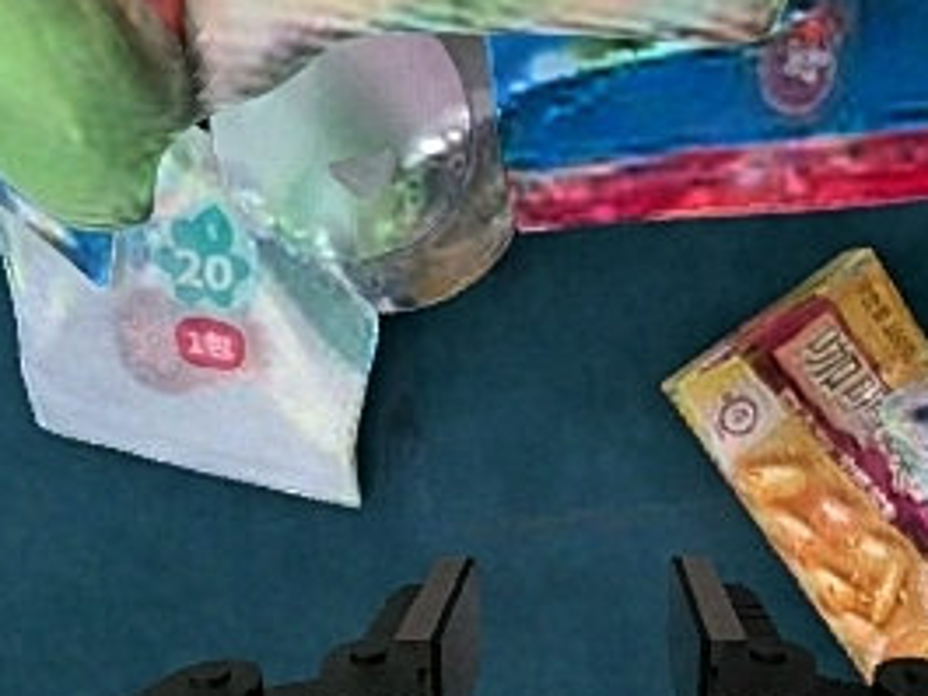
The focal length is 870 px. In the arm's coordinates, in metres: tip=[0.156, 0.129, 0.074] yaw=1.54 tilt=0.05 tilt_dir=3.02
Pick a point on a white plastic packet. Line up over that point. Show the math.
White plastic packet: at (120, 372)
Spot straight below the gripper: (578, 462)
Offset right in the image ≈ -0.140 m
Offset up in the image ≈ 0.034 m
Image right, in the arm's axes = (cos(yaw), sin(yaw)) = (cos(1.54), sin(1.54)) = (0.031, 1.000)
Image up, in the arm's axes = (-sin(yaw), cos(yaw)) = (-1.000, 0.031)
Move = offset right × image right + offset up × image up = -0.140 × (0.031, 1.000) + 0.034 × (-1.000, 0.031) = (-0.038, -0.139) m
New position = tip + move = (0.156, 0.129) + (-0.038, -0.139) = (0.118, -0.010) m
Length of the move = √((-0.038)² + (-0.139)²) = 0.144 m
Already lined up (within 0.02 m)? 0.144 ≥ 0.02, so no
